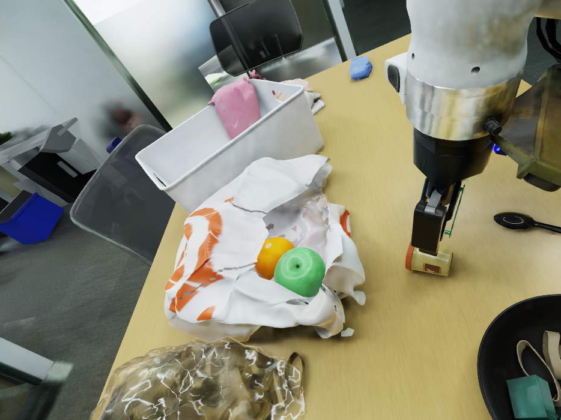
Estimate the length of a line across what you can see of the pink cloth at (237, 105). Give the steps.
True size ≈ 11.9 cm
Edges: (220, 117), (256, 94)
Size in pixels = sqrt((256 - 220)^2 + (117 - 94)^2) = 43 px
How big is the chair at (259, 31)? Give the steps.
True size ≈ 59.1 cm
Edges: (214, 50), (297, 17)
Size in pixels = sqrt((297 - 214)^2 + (50 - 17)^2) = 89 px
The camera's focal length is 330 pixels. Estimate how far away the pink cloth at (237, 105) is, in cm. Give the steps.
Distance = focal length * true size / size in pixels = 330 * 11.9 / 43 = 91.3 cm
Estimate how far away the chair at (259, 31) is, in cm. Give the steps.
Distance = focal length * true size / size in pixels = 330 * 59.1 / 89 = 219.1 cm
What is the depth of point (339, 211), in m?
0.581
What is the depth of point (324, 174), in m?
0.710
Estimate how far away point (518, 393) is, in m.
0.319
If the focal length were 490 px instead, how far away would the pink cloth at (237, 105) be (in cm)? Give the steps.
Distance = focal length * true size / size in pixels = 490 * 11.9 / 43 = 135.6 cm
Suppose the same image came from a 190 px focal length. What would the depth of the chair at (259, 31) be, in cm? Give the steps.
Distance = focal length * true size / size in pixels = 190 * 59.1 / 89 = 126.2 cm
